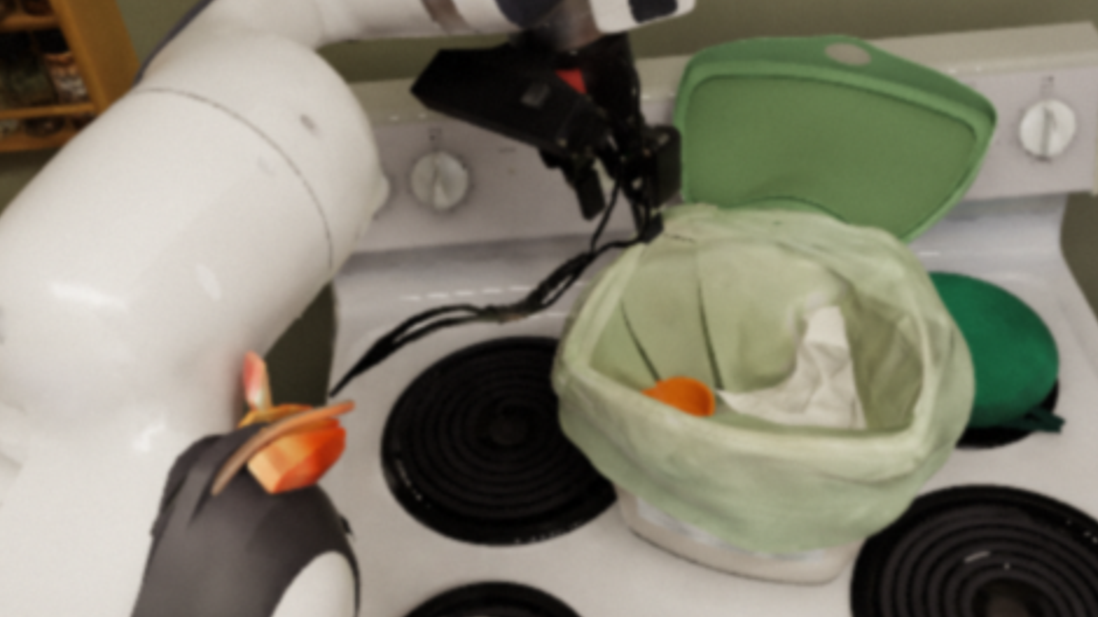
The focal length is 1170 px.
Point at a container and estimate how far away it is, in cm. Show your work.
Location: (732, 274)
Edge pixels: (591, 279), (948, 457)
Size in the image = √((948 - 591)² + (457 - 279)²) = 399 px
Actual size ≈ 29.3 cm
Distance = focal length · actual size / size in the image = 1170 · 29.3 / 399 = 85.9 cm
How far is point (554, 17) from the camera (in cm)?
73.7
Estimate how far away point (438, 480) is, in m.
1.033
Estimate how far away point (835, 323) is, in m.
0.905
